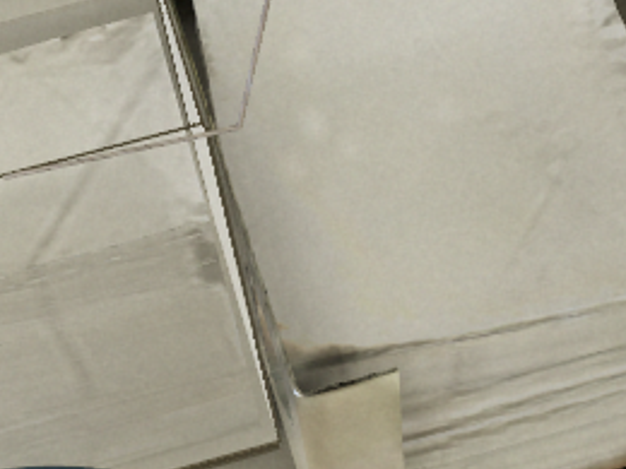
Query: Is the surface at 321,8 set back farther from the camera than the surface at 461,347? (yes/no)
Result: Yes.
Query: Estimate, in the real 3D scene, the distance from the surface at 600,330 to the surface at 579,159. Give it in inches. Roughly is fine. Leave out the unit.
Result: 2
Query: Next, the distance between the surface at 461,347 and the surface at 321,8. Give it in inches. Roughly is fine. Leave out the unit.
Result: 4
